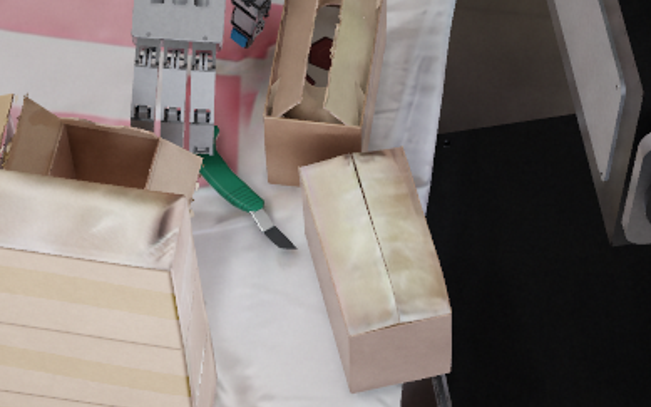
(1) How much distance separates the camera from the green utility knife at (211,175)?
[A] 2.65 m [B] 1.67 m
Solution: [A] 2.65 m
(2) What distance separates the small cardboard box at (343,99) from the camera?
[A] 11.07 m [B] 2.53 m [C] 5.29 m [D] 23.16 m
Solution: [B] 2.53 m
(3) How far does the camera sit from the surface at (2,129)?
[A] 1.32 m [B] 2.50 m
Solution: [B] 2.50 m
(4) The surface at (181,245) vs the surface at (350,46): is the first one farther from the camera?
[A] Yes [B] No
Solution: [B] No
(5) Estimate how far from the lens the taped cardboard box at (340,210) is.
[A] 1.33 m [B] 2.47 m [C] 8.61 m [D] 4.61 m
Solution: [B] 2.47 m
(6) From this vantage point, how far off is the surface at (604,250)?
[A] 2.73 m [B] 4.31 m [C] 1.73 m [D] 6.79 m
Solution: [A] 2.73 m
